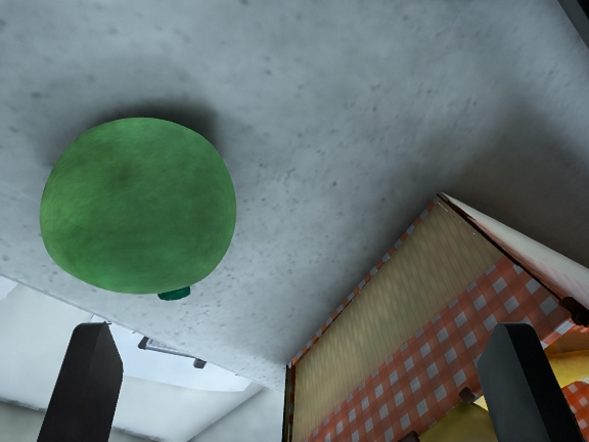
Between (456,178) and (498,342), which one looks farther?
(456,178)

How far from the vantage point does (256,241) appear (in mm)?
236

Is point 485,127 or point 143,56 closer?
point 143,56

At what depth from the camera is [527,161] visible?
0.250m

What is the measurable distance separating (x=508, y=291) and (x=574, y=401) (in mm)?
261

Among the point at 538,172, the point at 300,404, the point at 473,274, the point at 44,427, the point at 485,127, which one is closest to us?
the point at 44,427

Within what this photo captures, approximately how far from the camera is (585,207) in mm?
287

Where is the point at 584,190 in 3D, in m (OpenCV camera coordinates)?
(0.155, -0.016, 0.277)

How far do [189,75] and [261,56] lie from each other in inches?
1.02

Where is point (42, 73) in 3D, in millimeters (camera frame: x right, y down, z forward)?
(-82, -48, 161)

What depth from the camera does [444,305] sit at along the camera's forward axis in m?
0.210

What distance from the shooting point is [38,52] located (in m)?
0.156

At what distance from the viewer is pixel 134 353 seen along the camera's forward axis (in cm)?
50.9

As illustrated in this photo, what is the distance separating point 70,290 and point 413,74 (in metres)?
0.174

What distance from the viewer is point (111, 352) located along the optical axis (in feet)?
0.372

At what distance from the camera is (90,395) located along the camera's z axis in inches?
3.94

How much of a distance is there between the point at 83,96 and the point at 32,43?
0.022 m
